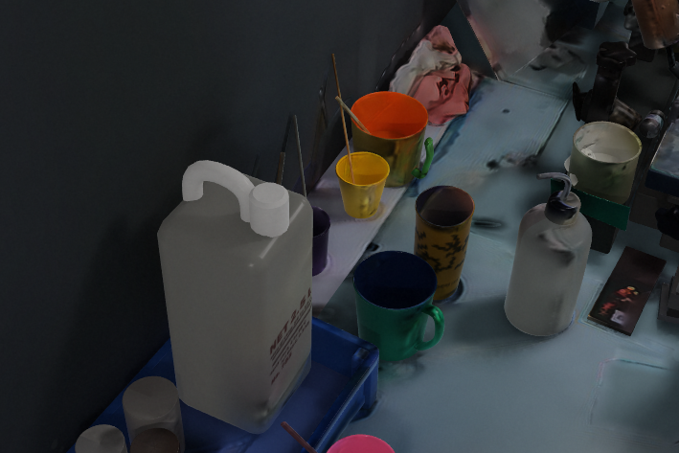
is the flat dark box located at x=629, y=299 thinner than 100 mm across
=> yes
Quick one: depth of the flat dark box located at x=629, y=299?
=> approx. 1236 mm
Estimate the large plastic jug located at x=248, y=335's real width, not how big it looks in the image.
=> approx. 141 mm
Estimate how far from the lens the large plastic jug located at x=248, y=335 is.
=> approx. 943 mm
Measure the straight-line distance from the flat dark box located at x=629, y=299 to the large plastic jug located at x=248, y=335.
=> approx. 497 mm
